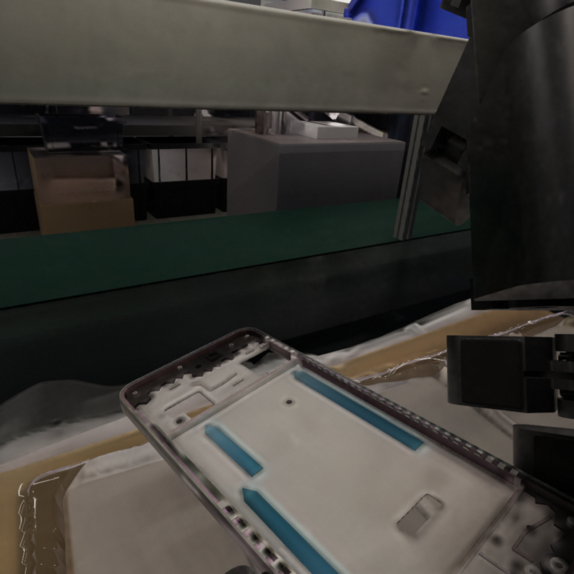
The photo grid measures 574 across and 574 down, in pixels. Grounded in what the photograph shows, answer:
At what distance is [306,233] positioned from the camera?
1.364 meters

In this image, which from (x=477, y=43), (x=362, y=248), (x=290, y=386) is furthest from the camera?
(x=362, y=248)

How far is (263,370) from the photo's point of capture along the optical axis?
421 mm

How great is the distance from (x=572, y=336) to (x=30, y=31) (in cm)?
23.1

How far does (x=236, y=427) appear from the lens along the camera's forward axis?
0.180 metres

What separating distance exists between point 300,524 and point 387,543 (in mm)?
26

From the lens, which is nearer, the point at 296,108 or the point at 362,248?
the point at 296,108

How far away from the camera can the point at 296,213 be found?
155.0 cm

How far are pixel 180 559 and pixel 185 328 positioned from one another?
24.69 inches

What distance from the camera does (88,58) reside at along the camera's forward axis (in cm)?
20.2

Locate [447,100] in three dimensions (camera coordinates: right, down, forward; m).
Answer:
(0.064, -0.075, 0.182)

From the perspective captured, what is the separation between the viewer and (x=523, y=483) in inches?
5.51

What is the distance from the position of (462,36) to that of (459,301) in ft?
2.016

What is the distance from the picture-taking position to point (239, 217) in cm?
146.9

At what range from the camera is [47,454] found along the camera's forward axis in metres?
0.279

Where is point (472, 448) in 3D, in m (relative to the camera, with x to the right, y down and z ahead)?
(0.062, 0.054, 0.152)

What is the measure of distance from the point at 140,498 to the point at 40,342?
0.609 metres

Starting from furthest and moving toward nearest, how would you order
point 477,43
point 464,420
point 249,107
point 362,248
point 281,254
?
point 362,248 > point 281,254 > point 464,420 > point 249,107 > point 477,43

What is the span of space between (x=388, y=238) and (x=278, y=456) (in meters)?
1.265

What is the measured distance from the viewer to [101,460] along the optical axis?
261 millimetres

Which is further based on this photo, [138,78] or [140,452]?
[140,452]

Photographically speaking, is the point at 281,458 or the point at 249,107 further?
the point at 249,107

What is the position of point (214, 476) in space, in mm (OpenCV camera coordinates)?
(-25, 66, 159)
